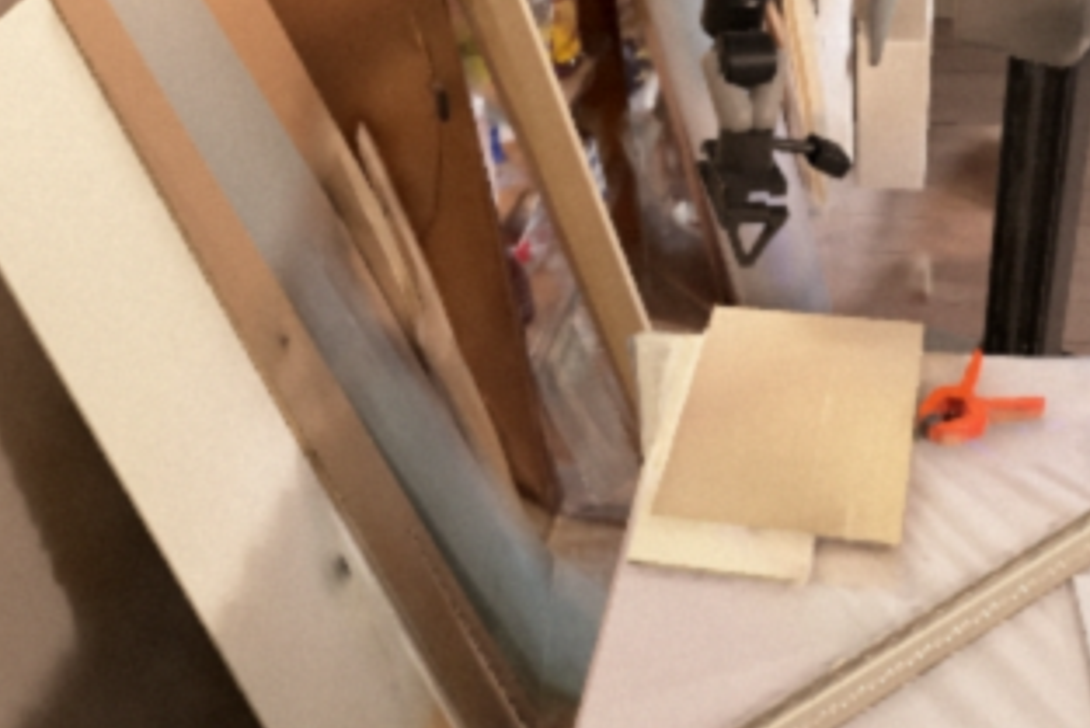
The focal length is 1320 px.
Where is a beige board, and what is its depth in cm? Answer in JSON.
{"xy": [740, 458], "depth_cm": 116.4}
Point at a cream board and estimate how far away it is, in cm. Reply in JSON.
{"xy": [687, 548], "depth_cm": 109.0}
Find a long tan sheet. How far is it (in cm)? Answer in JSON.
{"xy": [475, 405], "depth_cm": 210.1}
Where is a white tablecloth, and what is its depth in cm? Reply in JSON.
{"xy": [642, 670], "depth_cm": 100.6}
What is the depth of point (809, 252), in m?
2.619
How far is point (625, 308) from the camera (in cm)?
201.5
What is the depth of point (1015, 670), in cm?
98.4
